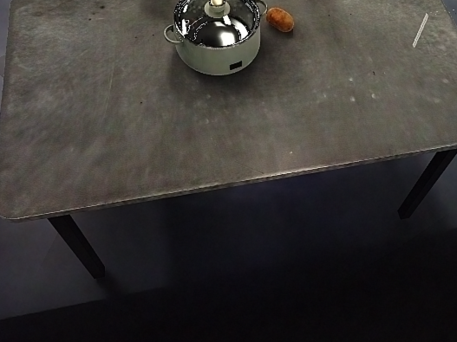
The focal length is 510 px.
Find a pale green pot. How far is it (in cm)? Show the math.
Position in the image: (246, 50)
Opposite edges: (176, 48), (259, 48)
Size in pixels = 259 - 176 = 83 px
True size: about 23.4 cm
Distance from the camera = focal length * true size / size in pixels = 510 * 23.4 / 83 = 143.8 cm
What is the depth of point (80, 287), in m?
1.833
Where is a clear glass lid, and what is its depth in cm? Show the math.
Position in the image: (203, 12)
Opposite edges: (173, 16), (260, 16)
Size in pixels = 260 - 173 = 87 px
True size: about 23.7 cm
Distance from the camera = focal length * true size / size in pixels = 510 * 23.7 / 87 = 138.9 cm
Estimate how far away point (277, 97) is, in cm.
144.8
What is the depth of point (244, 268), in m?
1.916
